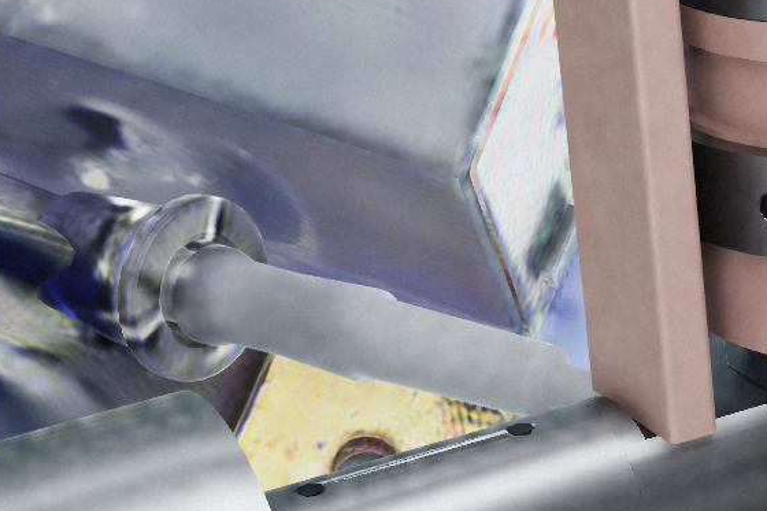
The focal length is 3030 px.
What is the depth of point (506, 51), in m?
0.687
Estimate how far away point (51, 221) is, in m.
0.716
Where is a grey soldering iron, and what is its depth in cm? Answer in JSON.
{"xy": [486, 360], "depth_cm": 62.8}
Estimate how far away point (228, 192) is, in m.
0.741
